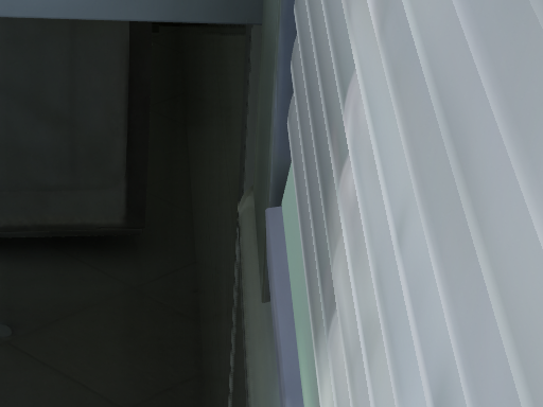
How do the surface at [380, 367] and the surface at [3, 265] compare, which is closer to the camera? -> The surface at [380, 367]
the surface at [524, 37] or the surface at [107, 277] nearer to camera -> The surface at [524, 37]
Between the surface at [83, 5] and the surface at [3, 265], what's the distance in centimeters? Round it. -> 57 cm
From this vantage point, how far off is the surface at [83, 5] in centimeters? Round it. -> 76 cm
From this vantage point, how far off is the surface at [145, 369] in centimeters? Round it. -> 120 cm
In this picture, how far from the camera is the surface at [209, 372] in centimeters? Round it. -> 113 cm
